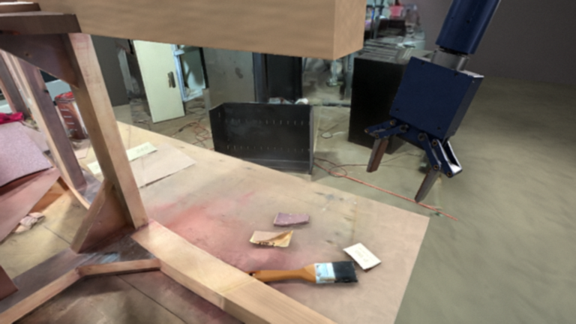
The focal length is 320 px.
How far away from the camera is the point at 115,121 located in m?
0.511

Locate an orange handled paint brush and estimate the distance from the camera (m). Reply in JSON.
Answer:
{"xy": [319, 274], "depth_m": 0.529}

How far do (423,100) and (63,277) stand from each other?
60.0 centimetres

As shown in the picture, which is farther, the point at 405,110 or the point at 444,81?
the point at 405,110

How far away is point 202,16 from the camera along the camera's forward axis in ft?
0.829

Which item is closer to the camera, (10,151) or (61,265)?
(61,265)

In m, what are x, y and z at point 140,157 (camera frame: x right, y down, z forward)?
(-0.419, -0.014, 0.914)

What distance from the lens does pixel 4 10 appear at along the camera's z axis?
368 millimetres

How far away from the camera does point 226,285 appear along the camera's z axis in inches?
19.11

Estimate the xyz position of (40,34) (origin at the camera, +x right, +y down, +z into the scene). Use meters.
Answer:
(-0.325, -0.166, 0.421)

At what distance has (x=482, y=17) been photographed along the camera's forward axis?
35.5cm

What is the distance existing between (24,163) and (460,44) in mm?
954

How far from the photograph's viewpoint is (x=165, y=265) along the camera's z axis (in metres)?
0.535

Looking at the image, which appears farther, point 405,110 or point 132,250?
point 132,250

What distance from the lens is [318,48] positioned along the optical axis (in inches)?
8.51

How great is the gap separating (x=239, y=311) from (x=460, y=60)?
17.36 inches

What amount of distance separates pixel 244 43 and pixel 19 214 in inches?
28.47

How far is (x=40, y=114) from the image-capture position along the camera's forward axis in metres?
0.627
